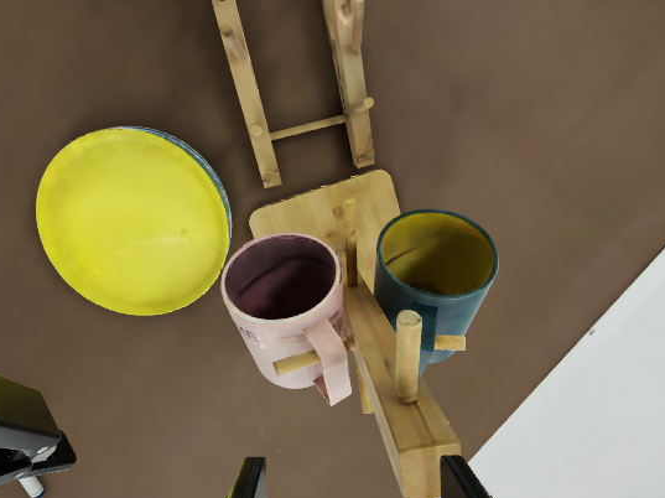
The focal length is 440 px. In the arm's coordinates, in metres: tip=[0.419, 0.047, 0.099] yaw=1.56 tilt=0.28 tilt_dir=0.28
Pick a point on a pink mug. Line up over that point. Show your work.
Pink mug: pixel (297, 269)
Spot straight below the gripper: (317, 312)
Gap right in the picture ≈ -0.010 m
Gap up in the picture ≈ 0.007 m
Picture right, in the arm's axes = (cos(yaw), sin(yaw)) = (cos(1.56), sin(1.56)) = (0.011, 1.000)
Picture up, in the arm's axes = (-sin(yaw), cos(yaw)) = (-1.000, 0.011)
Move = gap right × picture right + gap up × picture up = -0.010 × (0.011, 1.000) + 0.007 × (-1.000, 0.011) = (-0.007, -0.010) m
New position = tip + move = (0.419, 0.047) + (-0.007, -0.010) = (0.412, 0.037) m
Length of the move = √((-0.007)² + (-0.010)²) = 0.012 m
Lined up before the move (within 0.02 m)? 0.012 < 0.02, so yes
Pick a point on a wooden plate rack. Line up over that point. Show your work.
Wooden plate rack: pixel (352, 88)
Spot straight below the gripper: (317, 312)
Gap right in the picture ≈ 0.046 m
Gap up in the picture ≈ 0.154 m
Picture right, in the arm's axes = (cos(yaw), sin(yaw)) = (cos(1.56), sin(1.56)) = (0.011, 1.000)
Picture up, in the arm's axes = (-sin(yaw), cos(yaw)) = (-1.000, 0.011)
Move = gap right × picture right + gap up × picture up = 0.046 × (0.011, 1.000) + 0.154 × (-1.000, 0.011) = (-0.153, 0.048) m
New position = tip + move = (0.419, 0.047) + (-0.153, 0.048) = (0.266, 0.095) m
Length of the move = √((-0.153)² + 0.048²) = 0.160 m
Lined up before the move (within 0.02 m)? 0.160 ≥ 0.02, so no
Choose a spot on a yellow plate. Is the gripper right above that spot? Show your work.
Yellow plate: pixel (118, 188)
Spot straight below the gripper: (317, 312)
Gap right in the picture ≈ -0.181 m
Gap up in the picture ≈ 0.061 m
Picture right, in the arm's axes = (cos(yaw), sin(yaw)) = (cos(1.56), sin(1.56)) = (0.011, 1.000)
Picture up, in the arm's axes = (-sin(yaw), cos(yaw)) = (-1.000, 0.011)
Move = gap right × picture right + gap up × picture up = -0.181 × (0.011, 1.000) + 0.061 × (-1.000, 0.011) = (-0.063, -0.180) m
New position = tip + move = (0.419, 0.047) + (-0.063, -0.180) = (0.356, -0.133) m
Length of the move = √((-0.063)² + (-0.180)²) = 0.191 m
Lined up (within 0.02 m)? 0.191 ≥ 0.02, so no
